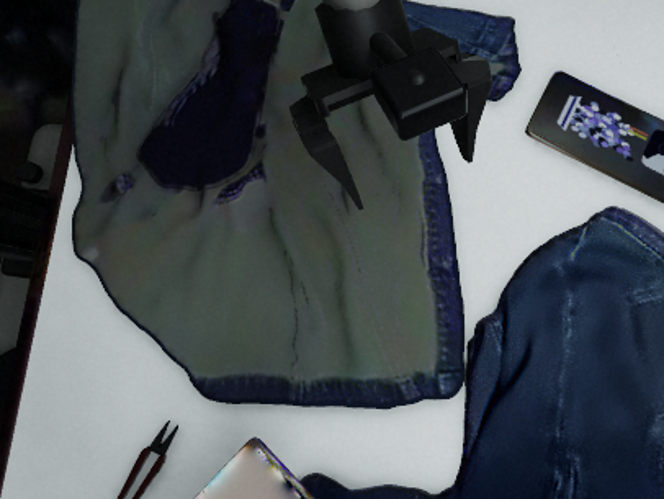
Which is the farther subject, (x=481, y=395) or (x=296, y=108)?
(x=481, y=395)

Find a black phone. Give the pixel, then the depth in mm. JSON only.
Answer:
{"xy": [655, 166], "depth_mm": 541}

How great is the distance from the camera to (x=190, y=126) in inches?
22.00

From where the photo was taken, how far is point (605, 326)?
51.7 centimetres

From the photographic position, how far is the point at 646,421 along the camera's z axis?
50.8cm

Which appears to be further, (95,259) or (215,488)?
(95,259)

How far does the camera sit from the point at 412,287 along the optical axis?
541 millimetres

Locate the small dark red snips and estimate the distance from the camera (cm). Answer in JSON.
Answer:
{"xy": [149, 449], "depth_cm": 53.5}

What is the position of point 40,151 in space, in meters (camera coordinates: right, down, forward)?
(-0.576, -0.198, 1.190)

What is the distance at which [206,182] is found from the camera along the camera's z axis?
0.547 metres

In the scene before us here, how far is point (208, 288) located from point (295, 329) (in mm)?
87

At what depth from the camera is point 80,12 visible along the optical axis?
1.934 feet

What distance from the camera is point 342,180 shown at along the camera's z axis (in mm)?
409

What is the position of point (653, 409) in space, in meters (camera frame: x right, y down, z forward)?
(0.283, 0.140, 0.510)

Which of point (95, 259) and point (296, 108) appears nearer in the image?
point (296, 108)

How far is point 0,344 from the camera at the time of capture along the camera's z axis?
1144 millimetres

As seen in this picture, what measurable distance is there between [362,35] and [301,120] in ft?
0.261

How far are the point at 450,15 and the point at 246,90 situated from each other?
22.5 centimetres

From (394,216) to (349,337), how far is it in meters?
0.119
